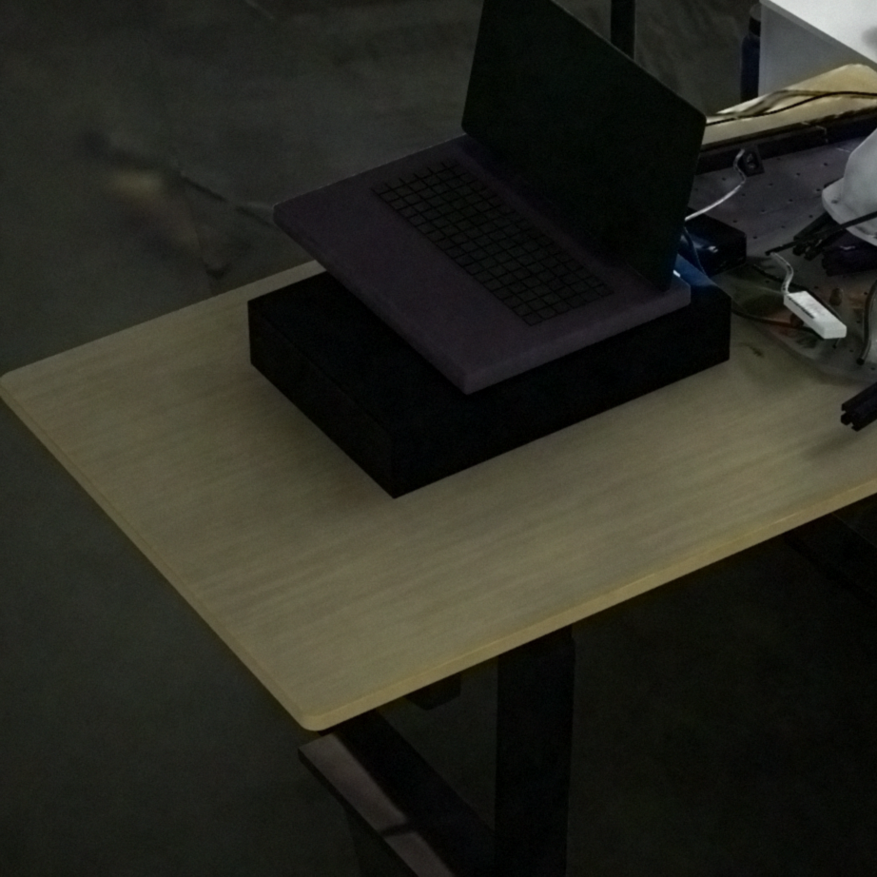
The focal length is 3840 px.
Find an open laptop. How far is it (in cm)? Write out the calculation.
Position in the image: (529, 229)
Edge pixels: (404, 340), (645, 70)
Size in pixels = √((645 - 404)² + (340 - 70)²) = 362 px
True size ≈ 39.2 cm
Depth = focal length · true size / size in pixels = 3840 · 39.2 / 362 = 415.8 cm
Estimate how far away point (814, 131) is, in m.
4.60
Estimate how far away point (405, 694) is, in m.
3.95
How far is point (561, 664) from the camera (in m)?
4.24
